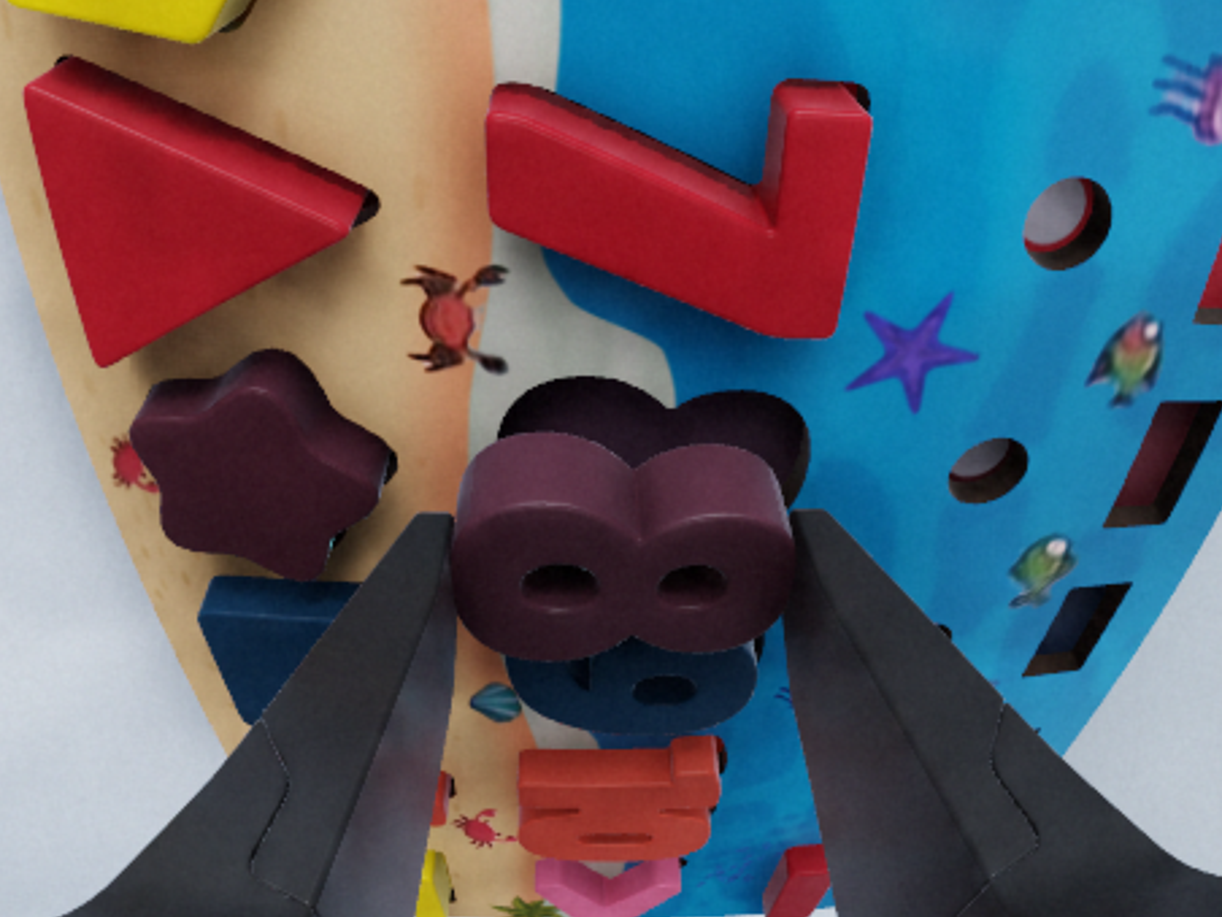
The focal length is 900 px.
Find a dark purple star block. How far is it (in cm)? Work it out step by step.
Pixel: (241, 493)
Opposite edges: (164, 381), (332, 544)
Span in pixels = √((332 - 164)² + (544 - 381)²) = 234 px
True span ≈ 3.0 cm
Distance from the camera = focal length · true span / span in pixels = 900 · 3.0 / 234 = 11.5 cm
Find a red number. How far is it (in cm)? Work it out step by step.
Pixel: (804, 244)
Opposite edges: (486, 208), (859, 208)
Span in pixels = 859 - 486 = 373 px
True span ≈ 3.7 cm
Distance from the camera = focal length · true span / span in pixels = 900 · 3.7 / 373 = 8.9 cm
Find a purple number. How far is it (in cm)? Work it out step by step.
Pixel: (706, 512)
Opposite edges: (452, 547), (794, 547)
Span in pixels = 794 - 452 = 342 px
True span ≈ 3.6 cm
Distance from the camera = focal length · true span / span in pixels = 900 · 3.6 / 342 = 9.5 cm
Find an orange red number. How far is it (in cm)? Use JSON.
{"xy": [601, 829], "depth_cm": 15.7}
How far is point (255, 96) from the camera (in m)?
0.085
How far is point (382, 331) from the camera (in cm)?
10.2
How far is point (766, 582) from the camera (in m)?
0.095
